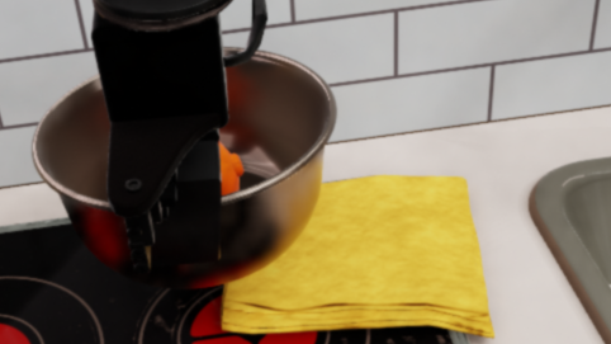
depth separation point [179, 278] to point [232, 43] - 0.120 m.
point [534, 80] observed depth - 0.491 m.
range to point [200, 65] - 0.247 m.
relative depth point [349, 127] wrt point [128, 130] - 0.235 m.
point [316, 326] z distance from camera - 0.371 m.
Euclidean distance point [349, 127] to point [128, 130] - 0.246 m.
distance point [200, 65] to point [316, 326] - 0.158 m.
